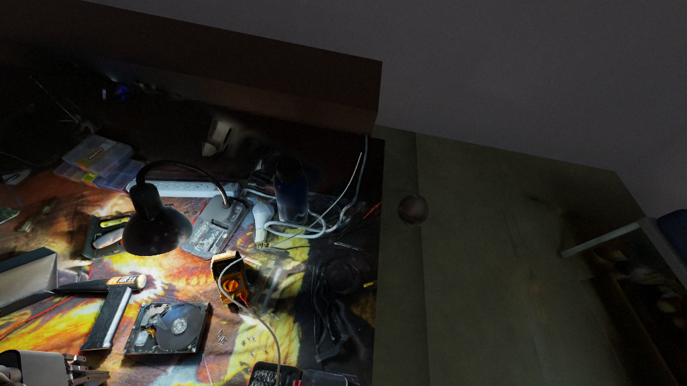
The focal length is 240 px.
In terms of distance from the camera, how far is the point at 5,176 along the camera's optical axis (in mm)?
709

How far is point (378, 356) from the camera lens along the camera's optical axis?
1186mm

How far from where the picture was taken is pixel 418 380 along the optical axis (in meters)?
1.150

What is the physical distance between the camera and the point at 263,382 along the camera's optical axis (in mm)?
508

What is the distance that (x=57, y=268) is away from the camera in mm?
596

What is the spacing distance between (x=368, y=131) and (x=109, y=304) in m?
0.964

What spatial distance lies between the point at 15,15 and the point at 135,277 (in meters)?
1.386

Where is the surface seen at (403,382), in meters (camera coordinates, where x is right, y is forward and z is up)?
(0.286, 1.137, -0.907)

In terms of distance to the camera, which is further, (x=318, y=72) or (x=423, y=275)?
(x=423, y=275)

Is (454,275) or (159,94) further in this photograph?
(454,275)

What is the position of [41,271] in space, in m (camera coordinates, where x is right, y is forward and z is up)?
(-0.743, 0.587, -0.192)

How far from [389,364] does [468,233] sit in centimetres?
98.9

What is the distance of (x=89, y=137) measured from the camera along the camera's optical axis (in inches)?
29.80

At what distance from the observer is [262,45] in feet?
3.729

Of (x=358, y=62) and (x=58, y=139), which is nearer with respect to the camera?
(x=58, y=139)

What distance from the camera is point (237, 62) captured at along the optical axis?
102.8 cm

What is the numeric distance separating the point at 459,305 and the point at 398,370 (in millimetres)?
503
